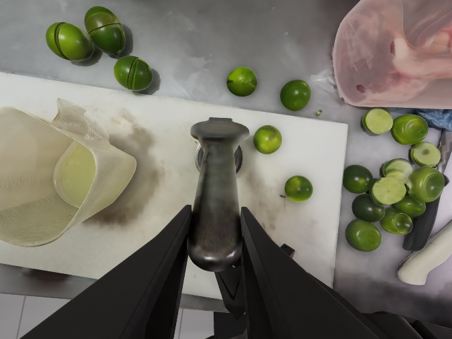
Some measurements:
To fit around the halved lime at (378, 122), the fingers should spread 4.4cm.
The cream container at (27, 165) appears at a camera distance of 24.9cm.
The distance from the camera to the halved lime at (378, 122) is 29.8cm.
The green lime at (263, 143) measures 4.2cm across.
